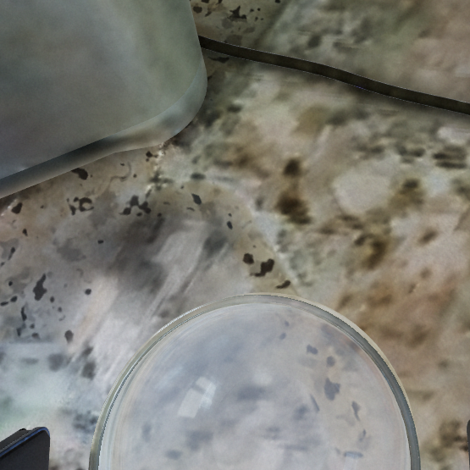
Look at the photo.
how far forward along the tool axis is the power cord near (275, 60) relative to the finger tips
Roughly is fine. -> 11 centimetres
In 3D, how far are the fingertips from the spot at (43, 143)? Roughly is fine. -> 14 centimetres
How far must the arm move sideways so the gripper is aligned with the spot at (169, 9)? Roughly is fine. -> Left 3 centimetres
how far should the hand go to the side and up or down to be in front of the power cord near (275, 60)
Roughly is fine. -> Right 0 centimetres; up 15 centimetres
Give me the depth of the spot at (169, 9). Roughly is fine. -> 17 centimetres
